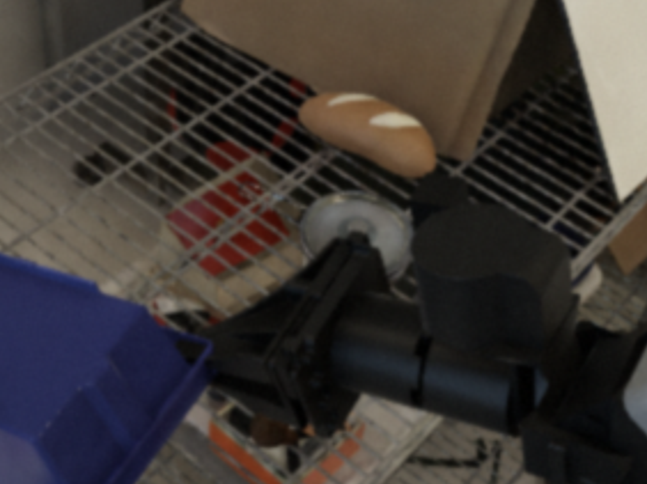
1. Is the spot at column 35, row 368 further away from the camera than the white flat board near column 627, row 63? Reply YES or NO.
NO
2. If you measured straight from the spot at column 67, row 420 to the white flat board near column 627, row 63 with a ruler, what would you get? In centimeters, please. Digits only.
67.6
3. Compared with the toy bread loaf near column 368, row 125, is the spot at column 67, row 420 farther from the camera? Reply YES or NO.
NO
4. Please determine whether the spot at column 168, row 358 is closer to the camera than the spot at column 44, row 17. Reply YES or NO.
YES
5. How far is the toy bread loaf near column 368, row 125 from the spot at column 560, row 69? In centimeters, please. Digits only.
83.3
